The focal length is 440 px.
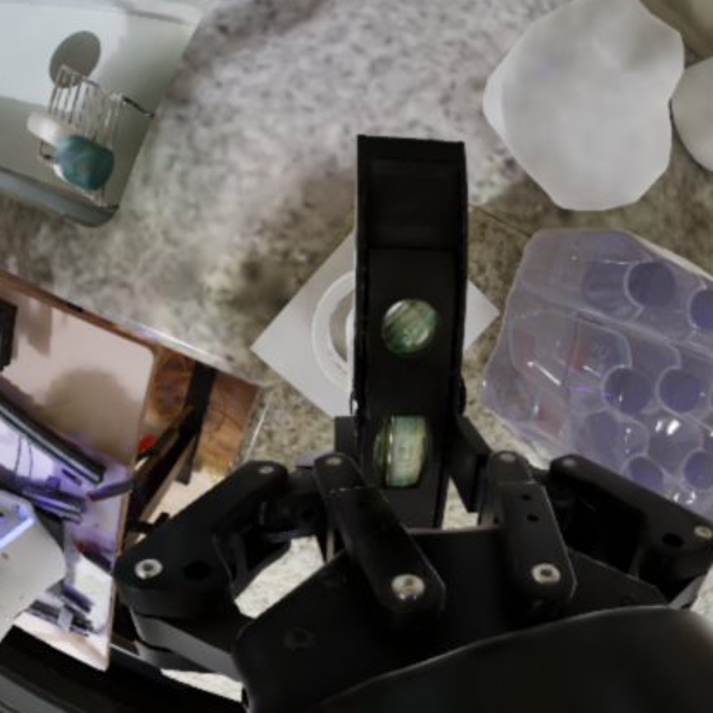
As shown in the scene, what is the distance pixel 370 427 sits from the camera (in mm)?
157

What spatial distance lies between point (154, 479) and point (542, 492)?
41.36 inches

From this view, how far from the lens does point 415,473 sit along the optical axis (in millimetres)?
166

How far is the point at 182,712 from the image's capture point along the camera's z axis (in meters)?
1.274

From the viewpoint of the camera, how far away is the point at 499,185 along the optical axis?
1.279ft

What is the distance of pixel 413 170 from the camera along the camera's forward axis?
0.142 meters

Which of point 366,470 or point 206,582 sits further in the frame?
point 366,470

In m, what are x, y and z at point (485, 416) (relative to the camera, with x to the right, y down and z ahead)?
(0.137, 0.064, 0.449)

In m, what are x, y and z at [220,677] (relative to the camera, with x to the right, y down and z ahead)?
(-0.211, 0.525, 0.560)

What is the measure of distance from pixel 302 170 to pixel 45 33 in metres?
0.643

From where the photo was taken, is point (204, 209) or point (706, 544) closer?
point (706, 544)

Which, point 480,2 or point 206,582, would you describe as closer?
point 206,582

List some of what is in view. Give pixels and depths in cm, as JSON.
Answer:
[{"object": "sink rack", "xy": [119, 100], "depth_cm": 38.2}, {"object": "white plastic bag", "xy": [598, 47], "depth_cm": 16.7}]

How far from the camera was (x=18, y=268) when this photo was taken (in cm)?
39.2

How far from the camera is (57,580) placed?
487 mm

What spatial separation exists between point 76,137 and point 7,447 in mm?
439

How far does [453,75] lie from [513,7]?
0.118 m

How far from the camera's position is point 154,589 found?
6.6 cm
